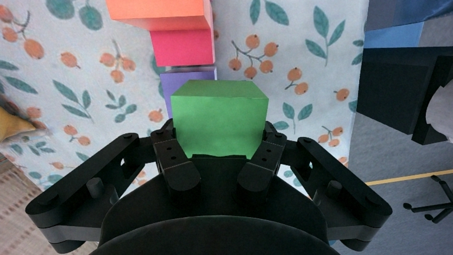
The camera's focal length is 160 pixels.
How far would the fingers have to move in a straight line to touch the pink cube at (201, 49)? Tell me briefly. Looks like 3.9 in.
